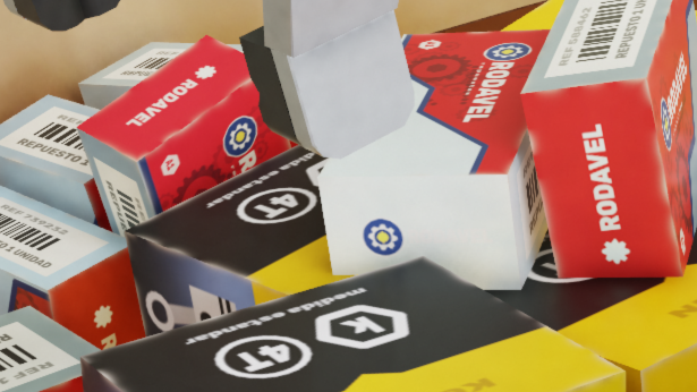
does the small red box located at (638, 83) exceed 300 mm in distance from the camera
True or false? True.
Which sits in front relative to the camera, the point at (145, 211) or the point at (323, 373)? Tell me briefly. The point at (323, 373), I think.
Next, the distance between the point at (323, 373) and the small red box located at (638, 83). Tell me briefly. roughly 81 mm
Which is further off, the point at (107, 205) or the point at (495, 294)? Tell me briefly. The point at (107, 205).
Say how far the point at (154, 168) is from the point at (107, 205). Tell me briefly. I get 27 mm.
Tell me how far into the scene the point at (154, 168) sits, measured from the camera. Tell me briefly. Depth: 486 mm.
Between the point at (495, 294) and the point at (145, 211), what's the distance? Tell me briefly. Roughly 97 mm.
